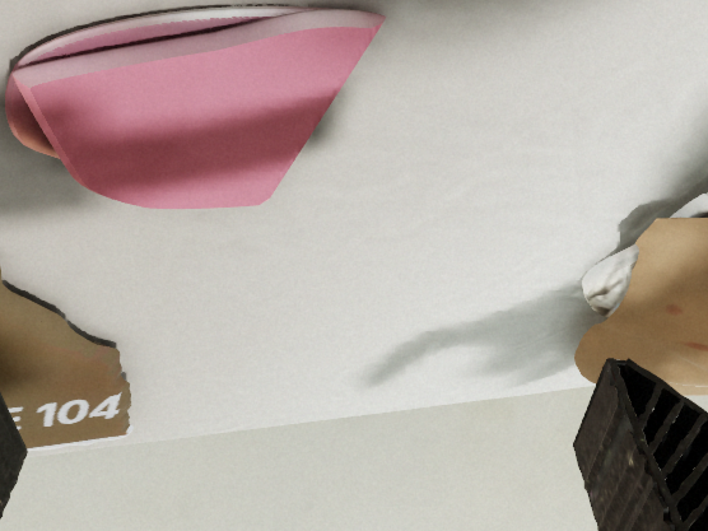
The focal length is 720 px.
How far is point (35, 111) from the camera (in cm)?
18.9
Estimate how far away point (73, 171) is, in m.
0.212
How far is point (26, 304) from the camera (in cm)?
28.6
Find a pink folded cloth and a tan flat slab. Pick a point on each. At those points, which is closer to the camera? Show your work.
Pink folded cloth: pixel (126, 106), depth ~ 19.2 cm
Tan flat slab: pixel (707, 327), depth ~ 38.7 cm
Comparison: 19.2 < 38.7
Answer: pink folded cloth
